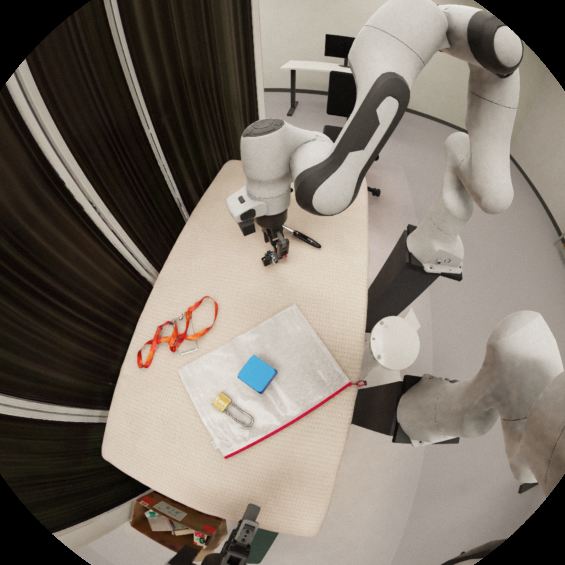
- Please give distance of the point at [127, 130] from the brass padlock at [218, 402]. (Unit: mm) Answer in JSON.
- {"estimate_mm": 867}
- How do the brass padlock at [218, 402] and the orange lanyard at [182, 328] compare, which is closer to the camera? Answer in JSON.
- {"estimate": "brass padlock"}
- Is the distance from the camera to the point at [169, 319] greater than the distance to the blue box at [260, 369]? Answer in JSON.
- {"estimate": true}
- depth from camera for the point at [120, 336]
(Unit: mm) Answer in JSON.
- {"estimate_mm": 580}
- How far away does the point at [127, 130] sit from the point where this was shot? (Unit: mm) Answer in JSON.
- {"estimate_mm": 550}
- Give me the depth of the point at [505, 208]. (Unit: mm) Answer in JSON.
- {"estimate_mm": 321}
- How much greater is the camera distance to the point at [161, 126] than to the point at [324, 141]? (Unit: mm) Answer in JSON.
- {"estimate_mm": 359}
